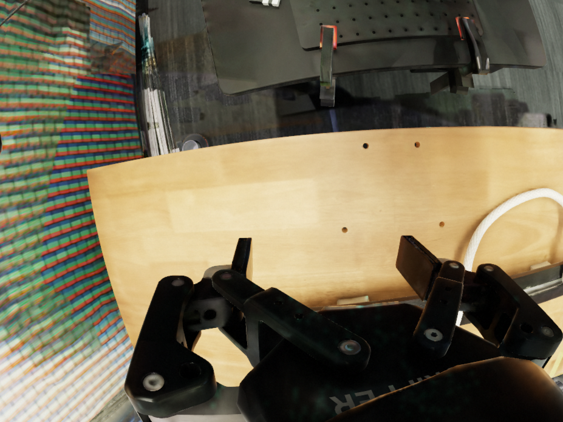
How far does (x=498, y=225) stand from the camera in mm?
386

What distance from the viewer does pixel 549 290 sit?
333mm

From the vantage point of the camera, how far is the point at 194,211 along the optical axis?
1.593 ft

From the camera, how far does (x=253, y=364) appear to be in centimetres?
9.7

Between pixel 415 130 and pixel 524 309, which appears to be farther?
pixel 415 130

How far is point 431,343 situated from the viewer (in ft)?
0.214

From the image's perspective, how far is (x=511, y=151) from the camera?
357 mm

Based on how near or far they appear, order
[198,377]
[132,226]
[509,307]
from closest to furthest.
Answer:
[198,377], [509,307], [132,226]

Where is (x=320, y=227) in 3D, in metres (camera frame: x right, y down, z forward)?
(0.061, 0.026, 0.448)

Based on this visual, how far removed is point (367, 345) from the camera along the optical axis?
0.067 meters

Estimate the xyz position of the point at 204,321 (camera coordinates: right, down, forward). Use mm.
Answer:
(-30, 43, 104)

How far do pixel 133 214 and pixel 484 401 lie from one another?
1.914ft

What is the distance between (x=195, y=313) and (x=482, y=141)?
46.2cm

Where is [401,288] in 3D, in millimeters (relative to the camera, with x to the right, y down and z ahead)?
(203, 130, 443)

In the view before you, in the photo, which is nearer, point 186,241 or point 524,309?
point 524,309

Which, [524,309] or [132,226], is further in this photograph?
[132,226]

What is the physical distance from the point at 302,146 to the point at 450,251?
0.299m

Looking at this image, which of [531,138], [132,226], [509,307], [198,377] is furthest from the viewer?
[132,226]

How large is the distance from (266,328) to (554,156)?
22.12 inches

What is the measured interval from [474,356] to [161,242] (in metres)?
0.534

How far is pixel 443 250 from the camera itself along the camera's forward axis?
416 millimetres

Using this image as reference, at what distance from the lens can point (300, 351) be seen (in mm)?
74

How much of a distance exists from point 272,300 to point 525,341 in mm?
88
